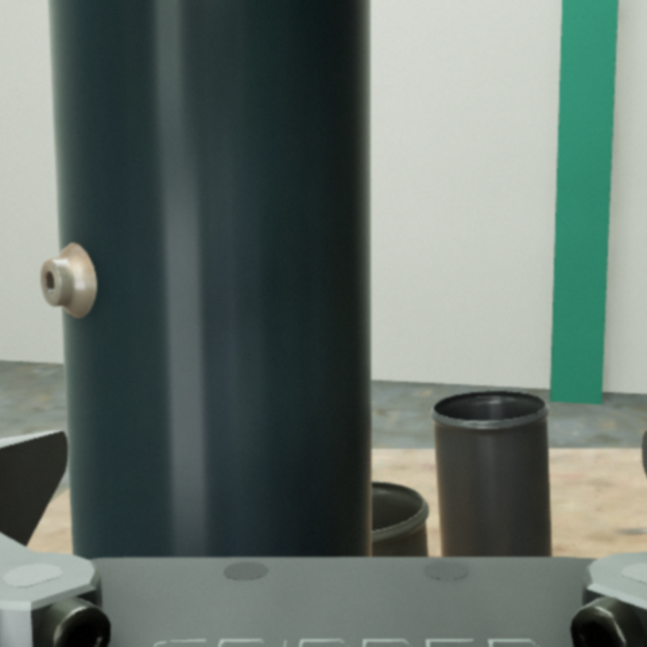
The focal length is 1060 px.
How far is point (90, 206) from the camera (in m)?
0.259
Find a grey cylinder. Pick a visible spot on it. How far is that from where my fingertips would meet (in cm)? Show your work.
Where the fingertips would meet: pixel (355, 429), depth ≈ 20.2 cm
Grey cylinder: pixel (504, 491), depth ≈ 76.1 cm
Ahead = object depth - fingertip depth = 76.1 - 20.2 = 55.9 cm
Right of the fingertips ≈ 10.1 cm
Down from the fingertips ≈ 10.0 cm
Distance = √(ahead² + right² + down²) = √(55.9² + 10.1² + 10.0²) = 57.7 cm
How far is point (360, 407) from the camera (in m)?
0.284
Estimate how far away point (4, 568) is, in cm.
9.1
